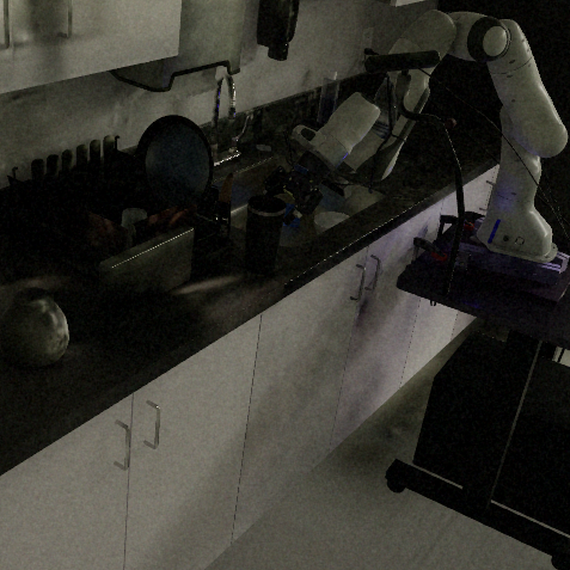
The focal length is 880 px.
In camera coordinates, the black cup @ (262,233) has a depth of 1.95 m.
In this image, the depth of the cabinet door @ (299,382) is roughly 2.28 m.
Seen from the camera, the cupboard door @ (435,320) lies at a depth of 3.08 m.
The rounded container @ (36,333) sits 1.54 m from the camera.
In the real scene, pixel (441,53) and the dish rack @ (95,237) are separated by 0.91 m, point to point.
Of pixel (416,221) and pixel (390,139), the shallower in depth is pixel (390,139).
